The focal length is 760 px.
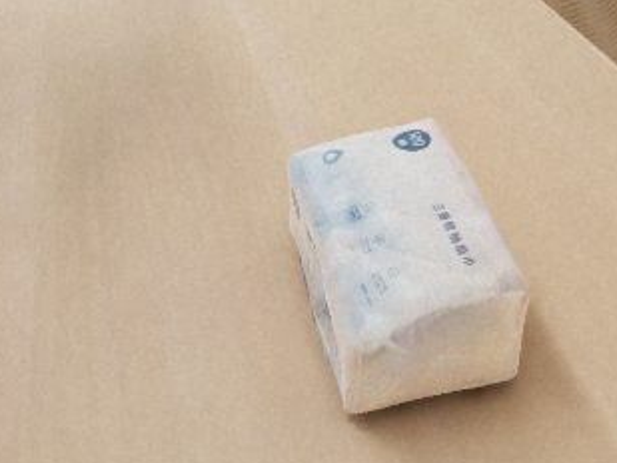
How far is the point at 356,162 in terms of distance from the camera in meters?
0.41

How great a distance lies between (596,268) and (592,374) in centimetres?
7.6

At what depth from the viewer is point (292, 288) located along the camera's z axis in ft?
1.47

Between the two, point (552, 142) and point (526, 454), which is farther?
point (552, 142)

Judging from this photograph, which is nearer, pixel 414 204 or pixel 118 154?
pixel 414 204

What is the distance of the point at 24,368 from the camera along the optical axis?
0.43m

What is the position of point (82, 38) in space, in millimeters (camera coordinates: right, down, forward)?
(-208, -180, 729)

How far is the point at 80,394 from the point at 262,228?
0.15m

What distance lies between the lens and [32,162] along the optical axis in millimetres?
583

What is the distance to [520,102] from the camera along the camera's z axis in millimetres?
562

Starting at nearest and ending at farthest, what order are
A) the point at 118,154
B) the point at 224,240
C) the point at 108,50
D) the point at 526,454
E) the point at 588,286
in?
the point at 526,454, the point at 588,286, the point at 224,240, the point at 118,154, the point at 108,50

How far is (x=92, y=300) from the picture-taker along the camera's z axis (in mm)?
464

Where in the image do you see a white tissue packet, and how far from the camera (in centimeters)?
[456, 296], 32.7 centimeters

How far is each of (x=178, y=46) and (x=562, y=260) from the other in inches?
16.21

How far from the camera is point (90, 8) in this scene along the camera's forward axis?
2.551ft

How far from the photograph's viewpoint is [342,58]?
2.111 feet

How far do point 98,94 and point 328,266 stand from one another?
1.177ft

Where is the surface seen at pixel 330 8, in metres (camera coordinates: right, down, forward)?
(0.022, -0.210, 0.717)
